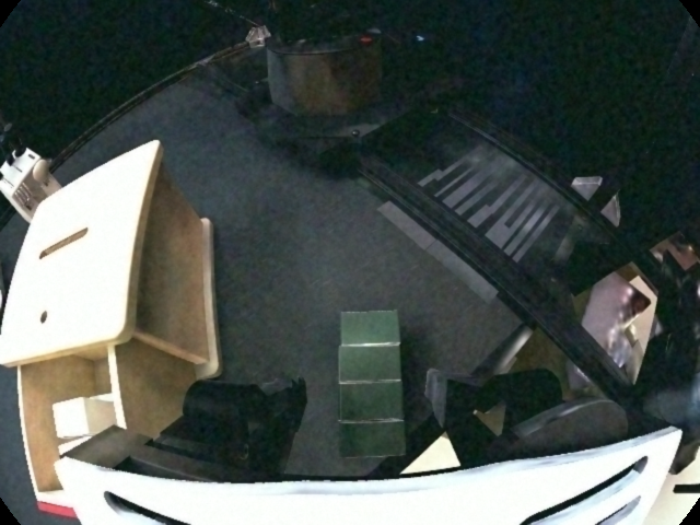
- the spot at (281, 359) ↔ the dark green block at (380, 403) distance: 0.084 metres
- estimated depth of the white knife block at (43, 188): 0.247 metres
- straight-line distance the white knife block at (43, 188) to the spot at (593, 210): 0.739 metres
- line length the spot at (560, 482) to the spot at (130, 44): 0.748 metres
- the spot at (214, 407) range from camera: 0.068 metres
